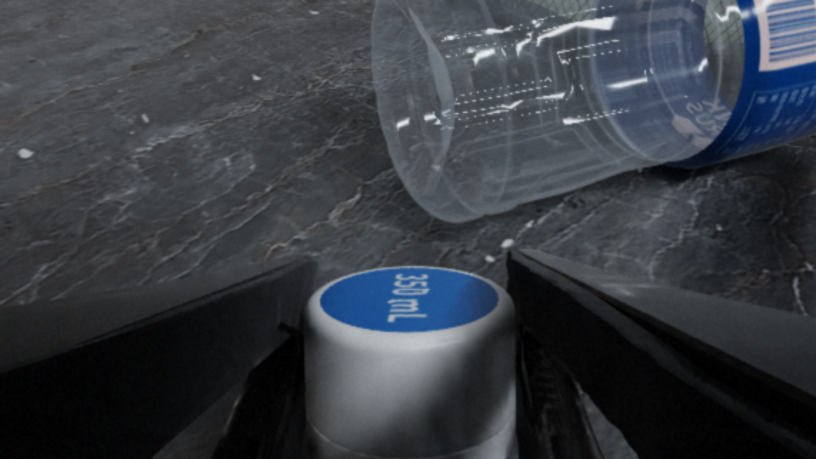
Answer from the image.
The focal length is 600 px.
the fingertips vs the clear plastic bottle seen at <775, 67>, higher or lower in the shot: lower
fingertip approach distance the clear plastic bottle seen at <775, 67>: 4.8 cm
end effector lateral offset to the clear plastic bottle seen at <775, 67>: 8.1 cm right
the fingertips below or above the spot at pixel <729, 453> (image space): above
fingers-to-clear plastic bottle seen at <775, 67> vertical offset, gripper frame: 3.1 cm up
